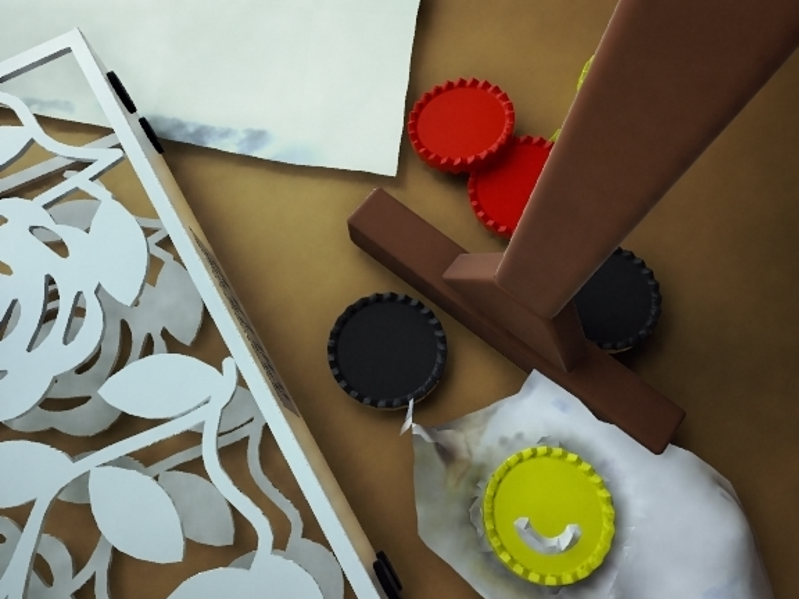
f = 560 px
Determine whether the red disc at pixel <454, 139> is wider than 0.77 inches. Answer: Yes
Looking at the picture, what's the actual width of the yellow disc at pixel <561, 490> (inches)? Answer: Probably around 1.3 inches.
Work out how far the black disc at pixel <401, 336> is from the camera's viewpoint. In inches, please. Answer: Its depth is about 6.0 inches.
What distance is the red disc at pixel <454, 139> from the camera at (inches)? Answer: The red disc at pixel <454, 139> sits about 6.5 inches away.
